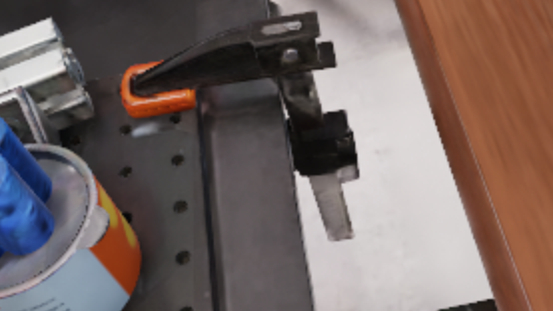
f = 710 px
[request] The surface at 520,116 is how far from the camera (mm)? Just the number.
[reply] 286
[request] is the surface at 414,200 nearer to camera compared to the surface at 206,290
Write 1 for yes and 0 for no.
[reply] 0
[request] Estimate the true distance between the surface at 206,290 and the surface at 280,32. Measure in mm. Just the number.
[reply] 120
